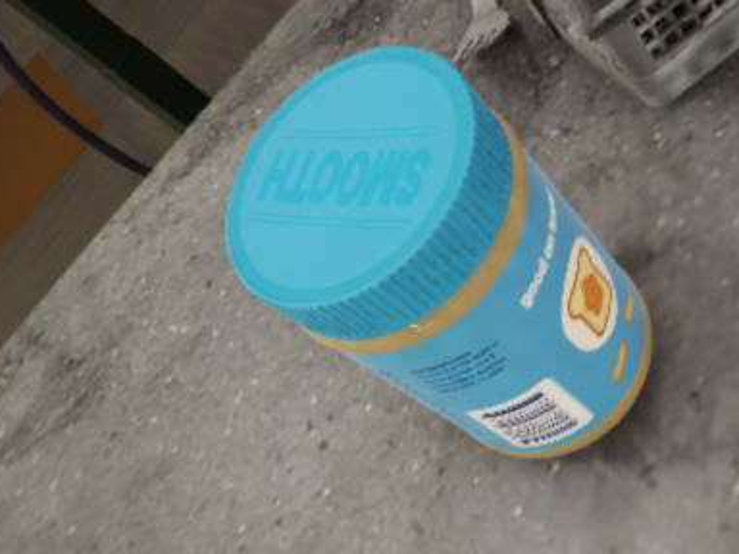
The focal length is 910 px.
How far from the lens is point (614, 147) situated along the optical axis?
33.1 cm

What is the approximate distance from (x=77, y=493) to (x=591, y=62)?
288 millimetres

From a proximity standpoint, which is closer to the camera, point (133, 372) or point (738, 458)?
point (738, 458)

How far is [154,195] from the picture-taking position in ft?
1.581

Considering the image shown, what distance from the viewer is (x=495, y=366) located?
0.761ft

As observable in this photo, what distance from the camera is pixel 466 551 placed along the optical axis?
11.62 inches

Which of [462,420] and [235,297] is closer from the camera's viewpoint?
[462,420]

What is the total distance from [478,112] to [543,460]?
13.6 centimetres

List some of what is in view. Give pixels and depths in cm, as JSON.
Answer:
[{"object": "blue jar", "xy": [586, 347], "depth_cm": 24.8}, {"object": "silver fork", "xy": [482, 31], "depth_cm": 38.6}]

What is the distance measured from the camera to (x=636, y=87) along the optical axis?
320 millimetres

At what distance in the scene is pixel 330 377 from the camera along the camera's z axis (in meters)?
0.360

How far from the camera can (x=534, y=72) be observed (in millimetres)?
370

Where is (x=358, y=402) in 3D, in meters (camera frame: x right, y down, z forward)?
(-0.004, 0.048, 0.346)

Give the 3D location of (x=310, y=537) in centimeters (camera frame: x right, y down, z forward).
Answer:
(-2.1, 9.4, 33.2)

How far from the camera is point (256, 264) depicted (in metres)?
0.220

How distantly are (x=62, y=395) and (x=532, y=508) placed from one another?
25.9 cm

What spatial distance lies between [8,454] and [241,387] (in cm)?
14.6

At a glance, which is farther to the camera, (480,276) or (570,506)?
(570,506)
